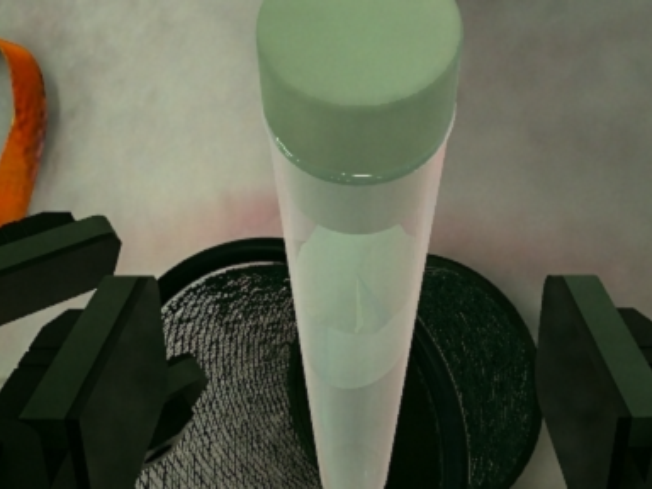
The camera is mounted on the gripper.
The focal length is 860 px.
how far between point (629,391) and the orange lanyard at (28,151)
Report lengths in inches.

11.3

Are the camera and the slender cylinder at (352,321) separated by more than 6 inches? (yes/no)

no

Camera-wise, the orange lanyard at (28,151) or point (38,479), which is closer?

point (38,479)

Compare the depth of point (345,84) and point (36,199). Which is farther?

point (36,199)

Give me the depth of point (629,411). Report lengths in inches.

3.7

